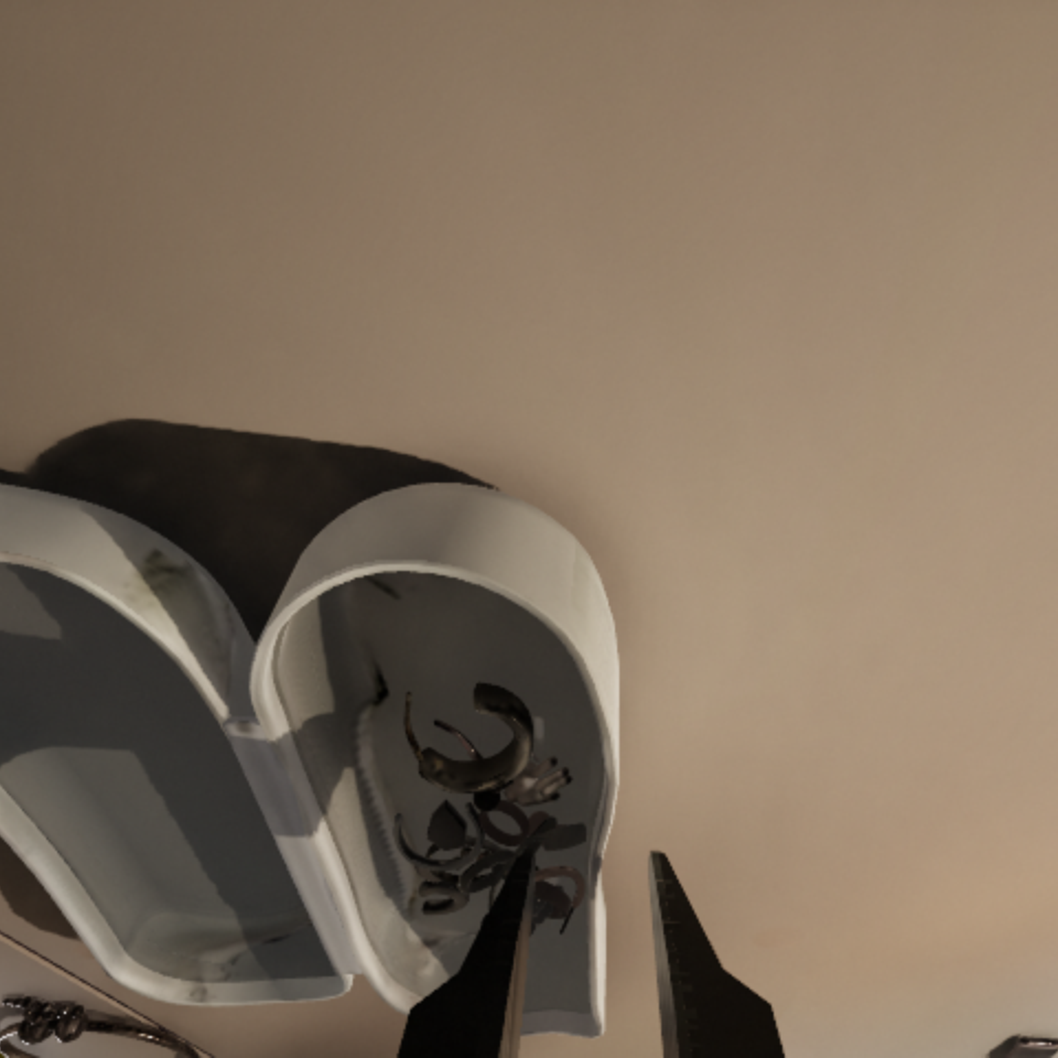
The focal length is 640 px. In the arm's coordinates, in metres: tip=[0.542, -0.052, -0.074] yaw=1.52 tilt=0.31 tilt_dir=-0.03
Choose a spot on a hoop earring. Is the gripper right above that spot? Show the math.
Hoop earring: at (499, 765)
Going straight down, the gripper lands at: (591, 826)
Gap right in the picture: about -0.018 m
Gap up in the picture: about 0.003 m
Picture right, in the arm's axes = (cos(yaw), sin(yaw)) = (cos(1.52), sin(1.52)) = (0.051, 0.999)
Picture up, in the arm's axes = (-sin(yaw), cos(yaw)) = (-0.999, 0.051)
Move = gap right * picture right + gap up * picture up = -0.018 * (0.051, 0.999) + 0.003 * (-0.999, 0.051) = (-0.004, -0.018) m
Goal = tip + move = (0.542, -0.052) + (-0.004, -0.018) = (0.538, -0.070) m
Length of the move = sqrt((-0.004)^2 + (-0.018)^2) = 0.018 m
Lined up (within 0.02 m)? 0.018 < 0.02, so yes
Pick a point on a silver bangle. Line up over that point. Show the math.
Silver bangle: at (45, 1021)
Going straight down, the gripper lands at: (591, 826)
Gap right in the picture: about -0.178 m
Gap up in the picture: about -0.134 m
Picture right, in the arm's axes = (cos(yaw), sin(yaw)) = (cos(1.52), sin(1.52)) = (0.051, 0.999)
Picture up, in the arm's axes = (-sin(yaw), cos(yaw)) = (-0.999, 0.051)
Move = gap right * picture right + gap up * picture up = -0.178 * (0.051, 0.999) + (-0.134) * (-0.999, 0.051) = (0.125, -0.185) m
Goal = tip + move = (0.542, -0.052) + (0.125, -0.185) = (0.667, -0.237) m
Length of the move = sqrt(0.125^2 + (-0.185)^2) = 0.223 m
Already lined up (within 0.02 m)? 0.223 >= 0.02, so no
